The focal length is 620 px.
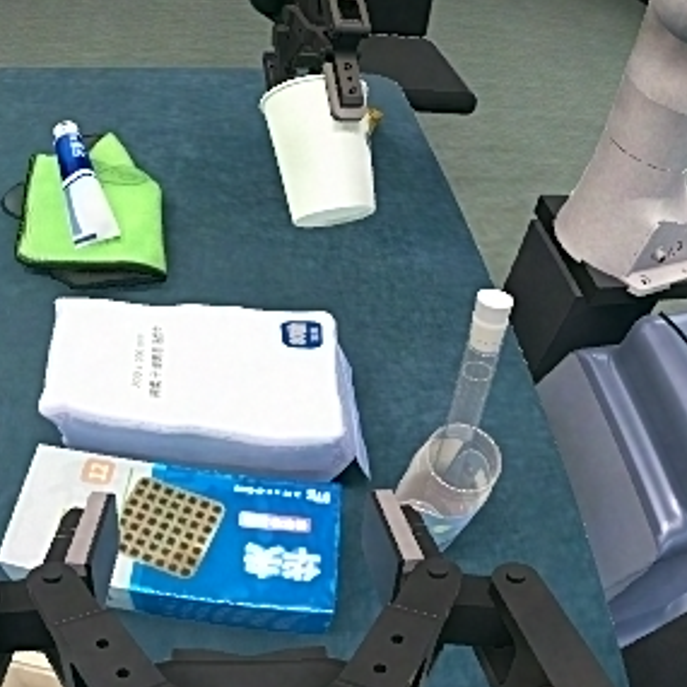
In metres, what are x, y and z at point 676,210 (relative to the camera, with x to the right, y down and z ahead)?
(0.381, -0.126, 0.621)

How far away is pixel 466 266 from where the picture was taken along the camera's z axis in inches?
26.71

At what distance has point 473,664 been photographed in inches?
15.79

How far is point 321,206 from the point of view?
0.366 m

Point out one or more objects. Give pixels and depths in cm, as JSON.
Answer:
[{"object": "clear tube", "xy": [485, 360], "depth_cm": 34.2}, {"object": "white paper cup", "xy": [300, 133], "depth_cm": 36.3}]

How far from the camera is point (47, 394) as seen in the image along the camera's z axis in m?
0.369

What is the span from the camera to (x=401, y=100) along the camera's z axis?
928 mm

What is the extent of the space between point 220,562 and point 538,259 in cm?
55.4

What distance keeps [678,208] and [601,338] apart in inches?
7.71

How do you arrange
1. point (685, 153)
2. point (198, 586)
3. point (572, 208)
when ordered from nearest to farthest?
point (198, 586) → point (685, 153) → point (572, 208)

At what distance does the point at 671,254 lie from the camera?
0.674m

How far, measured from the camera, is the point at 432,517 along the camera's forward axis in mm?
387

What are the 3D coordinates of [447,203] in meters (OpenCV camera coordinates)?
(0.132, -0.170, 0.753)

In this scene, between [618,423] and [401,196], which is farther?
[401,196]

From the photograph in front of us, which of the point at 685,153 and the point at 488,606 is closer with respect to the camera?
the point at 488,606

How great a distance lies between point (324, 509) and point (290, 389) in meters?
0.085

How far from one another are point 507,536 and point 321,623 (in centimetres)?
17.1

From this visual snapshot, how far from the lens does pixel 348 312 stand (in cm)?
60.5
